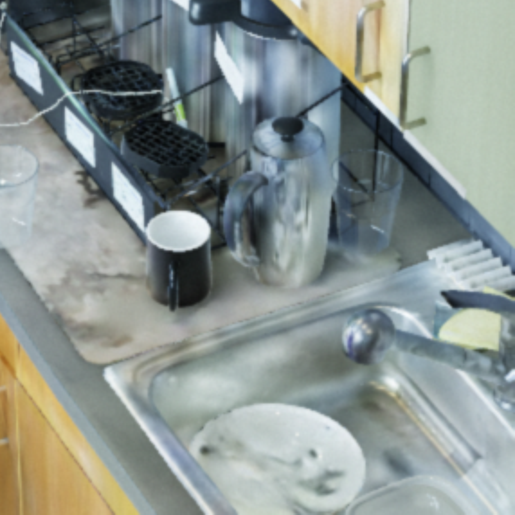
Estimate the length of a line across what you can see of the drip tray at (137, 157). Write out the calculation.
Actual size ≈ 11.0 cm
Edges: (126, 131), (201, 165)
Size in pixels = √((201 − 126)² + (165 − 131)²) = 82 px
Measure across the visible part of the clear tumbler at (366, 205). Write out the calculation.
Actual size ≈ 13.7 cm
Edges: (366, 149), (366, 255)
Size in pixels = 255 − 149 = 106 px
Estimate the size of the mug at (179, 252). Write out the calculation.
Actual size ≈ 12.5 cm
Edges: (179, 211), (179, 307)
Size in pixels = 307 − 211 = 96 px
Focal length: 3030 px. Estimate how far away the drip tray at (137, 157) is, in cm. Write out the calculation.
Distance = focal length × actual size / size in pixels = 3030 × 11.0 / 82 = 406.5 cm
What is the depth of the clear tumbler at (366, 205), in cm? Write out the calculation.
Distance = focal length × actual size / size in pixels = 3030 × 13.7 / 106 = 391.6 cm
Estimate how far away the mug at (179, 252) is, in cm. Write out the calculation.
Distance = focal length × actual size / size in pixels = 3030 × 12.5 / 96 = 394.5 cm
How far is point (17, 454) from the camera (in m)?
4.14
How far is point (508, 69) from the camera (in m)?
3.12
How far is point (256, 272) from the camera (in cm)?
391.2
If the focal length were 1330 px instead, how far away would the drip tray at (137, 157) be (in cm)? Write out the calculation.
Distance = focal length × actual size / size in pixels = 1330 × 11.0 / 82 = 178.4 cm
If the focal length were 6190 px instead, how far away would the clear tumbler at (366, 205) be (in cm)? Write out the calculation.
Distance = focal length × actual size / size in pixels = 6190 × 13.7 / 106 = 800.0 cm
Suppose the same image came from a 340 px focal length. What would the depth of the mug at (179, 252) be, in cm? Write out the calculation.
Distance = focal length × actual size / size in pixels = 340 × 12.5 / 96 = 44.3 cm
